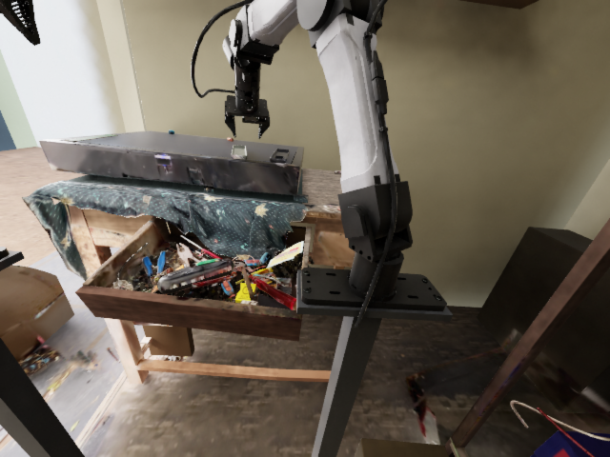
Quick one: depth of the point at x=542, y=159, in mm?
1246mm

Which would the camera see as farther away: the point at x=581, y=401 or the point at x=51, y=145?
The point at x=581, y=401

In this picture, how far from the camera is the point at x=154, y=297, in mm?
468mm

